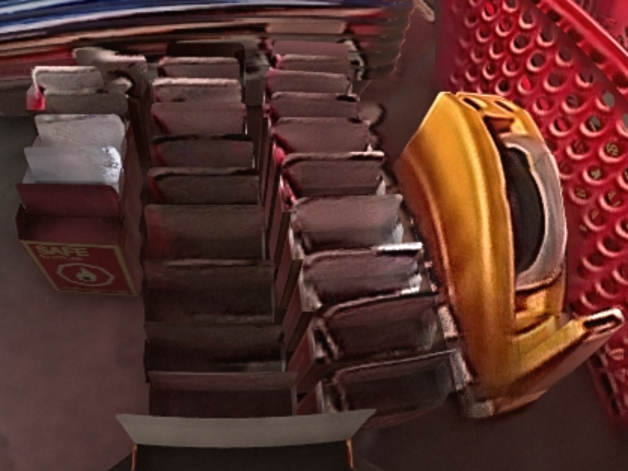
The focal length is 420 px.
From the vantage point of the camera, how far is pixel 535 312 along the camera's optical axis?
0.240 metres

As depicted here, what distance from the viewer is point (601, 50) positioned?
18.6cm

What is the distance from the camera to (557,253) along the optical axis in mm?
221

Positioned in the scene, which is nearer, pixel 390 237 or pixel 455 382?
pixel 390 237

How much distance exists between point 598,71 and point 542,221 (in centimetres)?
10.3

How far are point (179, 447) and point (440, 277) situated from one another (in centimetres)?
21.9

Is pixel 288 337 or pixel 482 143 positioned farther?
pixel 288 337

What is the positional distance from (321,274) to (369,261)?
0.082 ft

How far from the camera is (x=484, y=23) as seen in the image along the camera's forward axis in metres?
0.308

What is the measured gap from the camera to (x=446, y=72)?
39.9 cm

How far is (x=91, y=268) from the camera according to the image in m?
0.219

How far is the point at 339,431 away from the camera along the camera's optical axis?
100 mm

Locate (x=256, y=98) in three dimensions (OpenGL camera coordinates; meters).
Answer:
(-0.051, 0.125, -0.364)

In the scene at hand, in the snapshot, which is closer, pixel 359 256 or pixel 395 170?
pixel 359 256

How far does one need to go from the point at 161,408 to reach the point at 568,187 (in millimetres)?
299

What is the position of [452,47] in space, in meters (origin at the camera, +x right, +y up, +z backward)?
(0.145, 0.177, -0.370)

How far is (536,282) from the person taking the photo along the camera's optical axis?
0.239m
